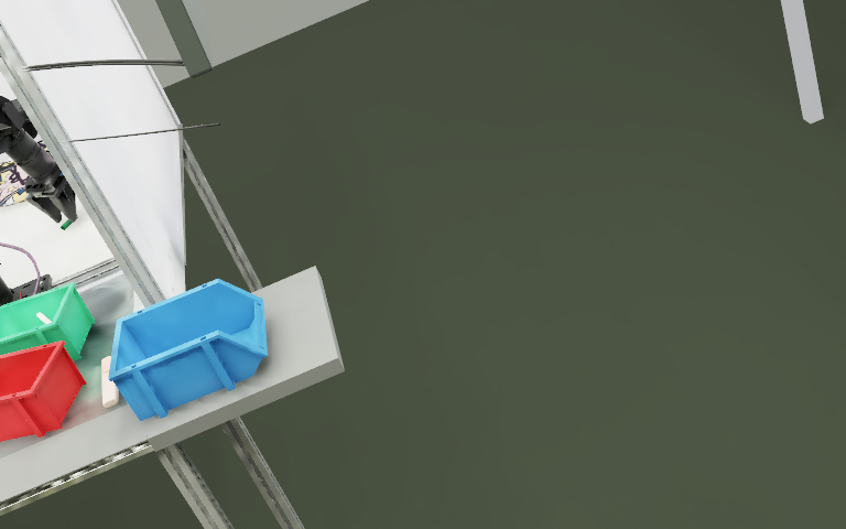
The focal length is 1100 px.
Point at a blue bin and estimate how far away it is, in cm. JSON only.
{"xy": [199, 348], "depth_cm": 149.5}
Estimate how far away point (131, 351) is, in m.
1.590
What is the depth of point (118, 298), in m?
1.880
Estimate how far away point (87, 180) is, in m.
1.620
